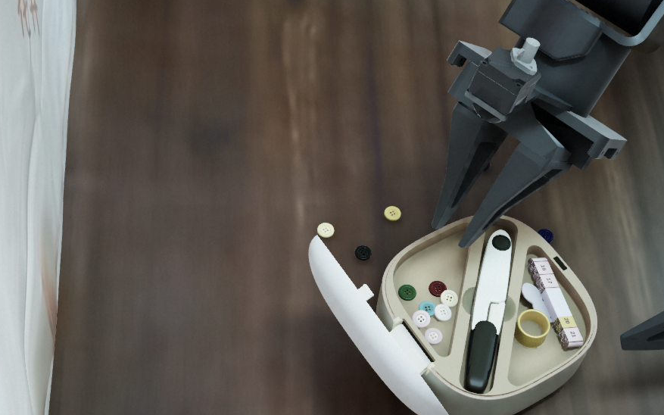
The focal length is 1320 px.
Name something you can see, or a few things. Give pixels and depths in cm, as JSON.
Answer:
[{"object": "folded tape measure", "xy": [569, 333], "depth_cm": 79.7}, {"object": "yellow ring thimble", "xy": [539, 320], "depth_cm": 80.4}]

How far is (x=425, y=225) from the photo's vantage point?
884mm

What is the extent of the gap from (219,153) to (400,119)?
131 millimetres

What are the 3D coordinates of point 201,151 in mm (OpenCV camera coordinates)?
(-89, -38, 901)

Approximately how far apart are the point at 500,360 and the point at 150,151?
0.282m

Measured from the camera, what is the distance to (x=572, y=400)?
0.819m

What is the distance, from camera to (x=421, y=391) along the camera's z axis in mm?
683

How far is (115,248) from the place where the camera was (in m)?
0.850

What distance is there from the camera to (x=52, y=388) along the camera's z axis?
2.592 feet

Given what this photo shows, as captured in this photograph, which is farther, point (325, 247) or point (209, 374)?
point (209, 374)

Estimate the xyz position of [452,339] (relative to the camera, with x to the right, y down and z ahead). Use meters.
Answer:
(0.072, 0.079, 0.790)

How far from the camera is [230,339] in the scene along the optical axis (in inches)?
32.30

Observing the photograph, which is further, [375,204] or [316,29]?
[316,29]

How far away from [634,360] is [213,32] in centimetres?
37.8

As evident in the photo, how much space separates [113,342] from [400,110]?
27.0 centimetres

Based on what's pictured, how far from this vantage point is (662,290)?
0.872 m

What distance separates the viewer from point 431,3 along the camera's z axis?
3.282 ft

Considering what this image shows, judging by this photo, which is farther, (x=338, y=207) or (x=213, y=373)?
(x=338, y=207)
